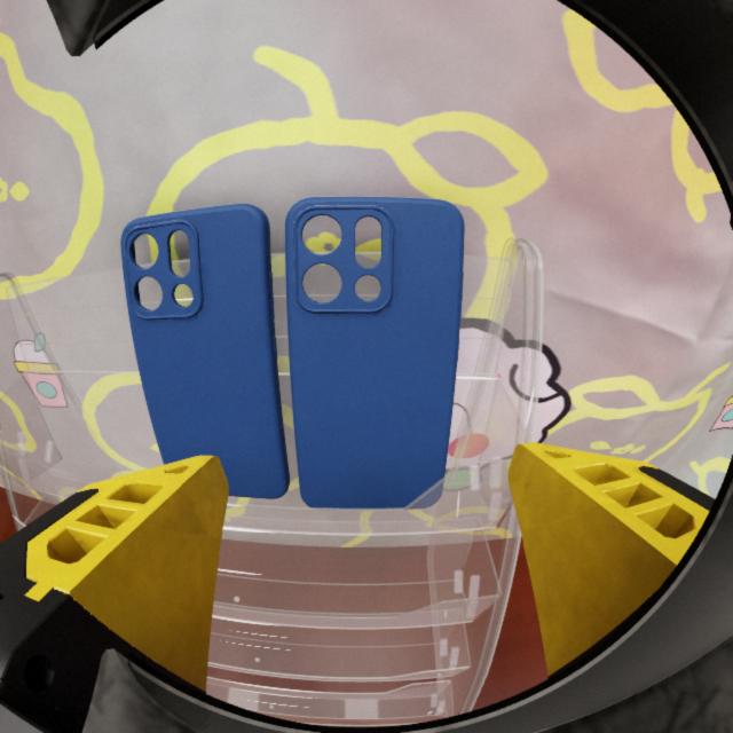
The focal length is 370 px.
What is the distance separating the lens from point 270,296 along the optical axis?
0.495ft

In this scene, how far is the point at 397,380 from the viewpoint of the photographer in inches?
6.23

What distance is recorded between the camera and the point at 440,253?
142 millimetres

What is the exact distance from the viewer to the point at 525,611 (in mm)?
294

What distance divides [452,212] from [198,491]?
0.434ft

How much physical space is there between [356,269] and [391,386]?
0.170ft

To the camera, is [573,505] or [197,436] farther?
[197,436]

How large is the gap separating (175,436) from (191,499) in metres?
0.113

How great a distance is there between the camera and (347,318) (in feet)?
0.489

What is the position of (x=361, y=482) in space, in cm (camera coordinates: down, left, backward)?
(5.7, 0.3, -17.4)

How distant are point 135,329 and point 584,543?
187 millimetres

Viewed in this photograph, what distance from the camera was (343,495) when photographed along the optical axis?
0.176m

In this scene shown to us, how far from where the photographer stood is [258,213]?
135 mm

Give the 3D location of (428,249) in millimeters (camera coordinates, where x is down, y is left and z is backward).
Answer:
(-47, -25, -141)

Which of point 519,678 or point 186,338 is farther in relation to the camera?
point 519,678

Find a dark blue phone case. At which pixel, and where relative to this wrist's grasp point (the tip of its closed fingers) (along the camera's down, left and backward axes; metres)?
[363,363], offset (-0.029, 0.002, -0.058)

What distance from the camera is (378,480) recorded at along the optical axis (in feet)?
0.571

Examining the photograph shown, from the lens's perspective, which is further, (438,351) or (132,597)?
(438,351)
